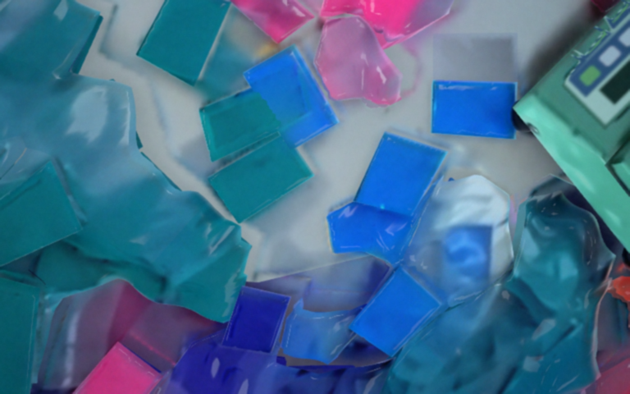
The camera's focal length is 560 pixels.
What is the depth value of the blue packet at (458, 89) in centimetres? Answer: 42.2 centimetres
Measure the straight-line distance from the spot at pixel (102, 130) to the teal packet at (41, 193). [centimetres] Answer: 5.5 centimetres
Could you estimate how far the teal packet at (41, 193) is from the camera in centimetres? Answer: 34.6 centimetres
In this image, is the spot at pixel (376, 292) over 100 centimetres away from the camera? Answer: No
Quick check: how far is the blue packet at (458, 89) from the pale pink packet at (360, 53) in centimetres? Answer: 8.1 centimetres
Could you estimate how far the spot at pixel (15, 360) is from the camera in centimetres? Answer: 35.9 centimetres
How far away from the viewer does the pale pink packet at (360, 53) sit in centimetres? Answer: 40.5 centimetres
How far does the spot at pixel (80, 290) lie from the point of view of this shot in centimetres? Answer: 36.8 centimetres
